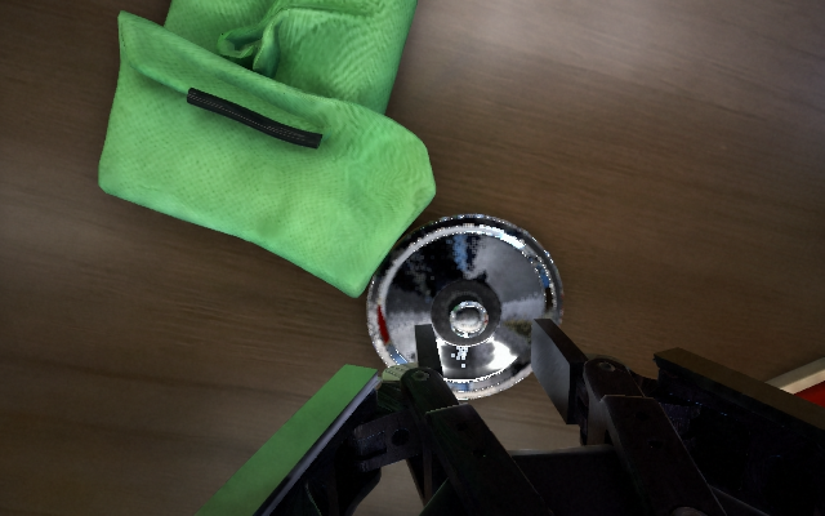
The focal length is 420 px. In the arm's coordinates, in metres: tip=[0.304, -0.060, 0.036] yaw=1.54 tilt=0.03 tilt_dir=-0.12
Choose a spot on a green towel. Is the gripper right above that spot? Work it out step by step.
Green towel: at (317, 177)
Going straight down, the gripper lands at: (467, 311)
Gap right in the image: about -0.062 m
Gap up in the image: about 0.066 m
Image right, in the arm's axes = (cos(yaw), sin(yaw)) = (cos(1.54), sin(1.54)) = (0.031, 1.000)
Image up, in the arm's axes = (-sin(yaw), cos(yaw)) = (-1.000, 0.031)
Move = gap right * image right + gap up * image up = -0.062 * (0.031, 1.000) + 0.066 * (-1.000, 0.031) = (-0.068, -0.060) m
Goal = tip + move = (0.304, -0.060) + (-0.068, -0.060) = (0.236, -0.120) m
Distance to move = sqrt((-0.068)^2 + (-0.060)^2) = 0.091 m
Lined up (within 0.02 m)? 0.091 >= 0.02, so no
